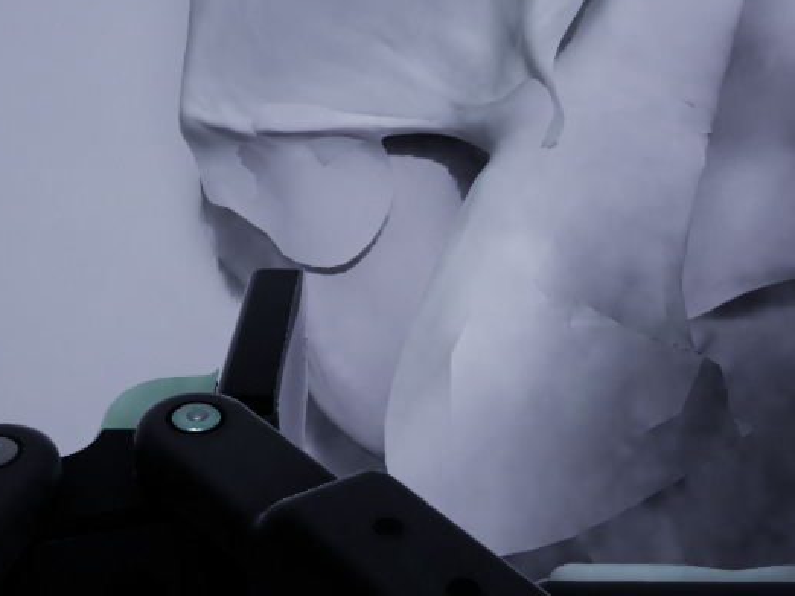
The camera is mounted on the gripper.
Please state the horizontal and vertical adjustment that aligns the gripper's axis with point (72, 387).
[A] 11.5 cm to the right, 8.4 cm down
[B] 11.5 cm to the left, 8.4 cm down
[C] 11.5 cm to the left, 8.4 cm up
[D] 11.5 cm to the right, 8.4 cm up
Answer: B
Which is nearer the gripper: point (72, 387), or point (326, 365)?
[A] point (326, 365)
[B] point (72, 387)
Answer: A
